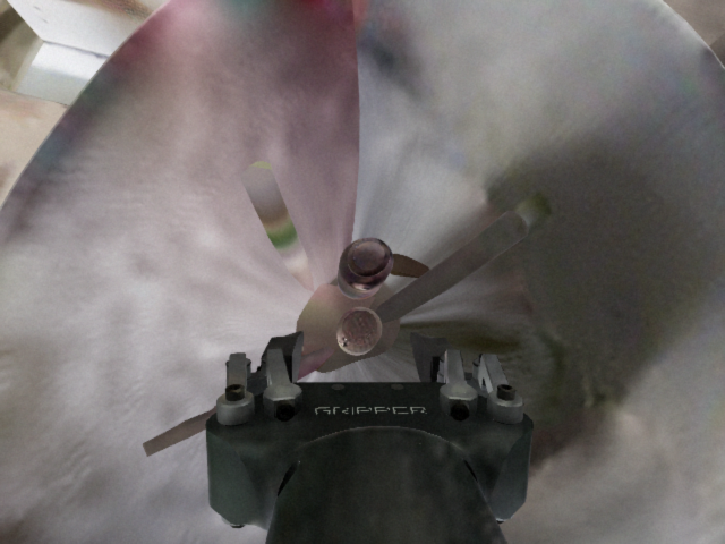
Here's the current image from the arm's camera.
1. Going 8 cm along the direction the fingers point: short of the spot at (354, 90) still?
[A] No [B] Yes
[A] No
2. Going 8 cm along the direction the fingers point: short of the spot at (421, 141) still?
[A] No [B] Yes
[A] No
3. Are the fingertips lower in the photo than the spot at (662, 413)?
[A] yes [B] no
[B] no
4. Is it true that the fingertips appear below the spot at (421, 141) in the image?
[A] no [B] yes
[B] yes
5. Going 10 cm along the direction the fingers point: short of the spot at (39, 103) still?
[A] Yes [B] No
[B] No
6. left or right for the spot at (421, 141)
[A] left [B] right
[B] right
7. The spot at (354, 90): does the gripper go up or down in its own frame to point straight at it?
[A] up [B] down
[A] up
